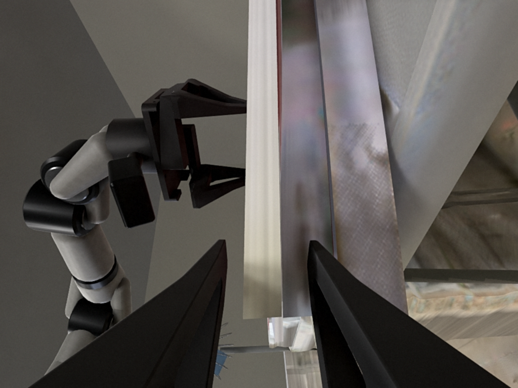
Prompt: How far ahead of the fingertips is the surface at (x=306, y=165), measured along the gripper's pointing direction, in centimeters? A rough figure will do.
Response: about 6 cm

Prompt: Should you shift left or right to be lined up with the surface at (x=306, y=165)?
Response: right

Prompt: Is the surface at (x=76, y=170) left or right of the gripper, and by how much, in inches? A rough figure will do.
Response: left by 7 in

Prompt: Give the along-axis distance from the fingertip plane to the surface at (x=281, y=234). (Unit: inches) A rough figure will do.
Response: about 1 in

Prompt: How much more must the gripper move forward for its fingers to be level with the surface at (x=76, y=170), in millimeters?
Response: about 149 mm

